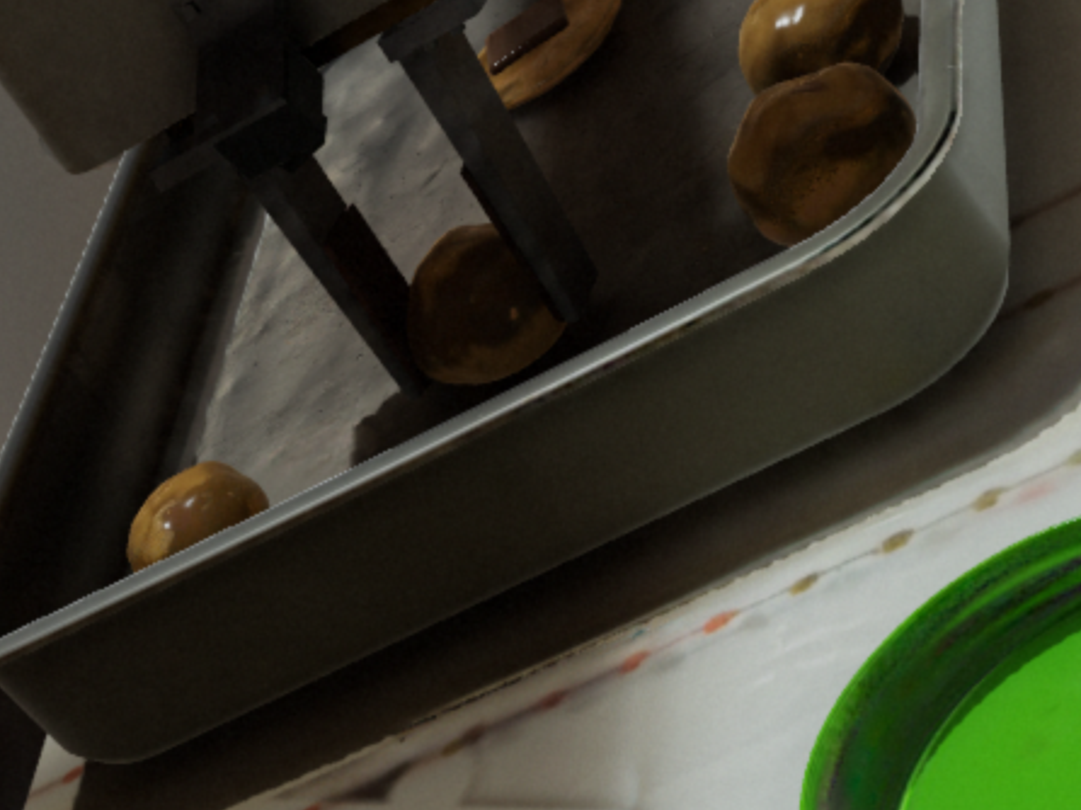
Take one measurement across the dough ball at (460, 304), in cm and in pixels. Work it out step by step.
Physical size ≈ 3.8 cm
Edges: (424, 255), (512, 373)
Size in the image = √((512 − 424)² + (373 − 255)²) = 147 px
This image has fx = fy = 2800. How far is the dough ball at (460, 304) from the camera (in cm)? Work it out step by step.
Depth = focal length × physical size ÷ size in the image = 2800 × 3.8 ÷ 147 = 72.4 cm
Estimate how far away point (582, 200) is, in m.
0.784
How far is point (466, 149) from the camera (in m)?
0.695
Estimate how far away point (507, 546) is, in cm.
64.2
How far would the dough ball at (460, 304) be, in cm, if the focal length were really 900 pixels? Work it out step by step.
Depth = focal length × physical size ÷ size in the image = 900 × 3.8 ÷ 147 = 23.3 cm
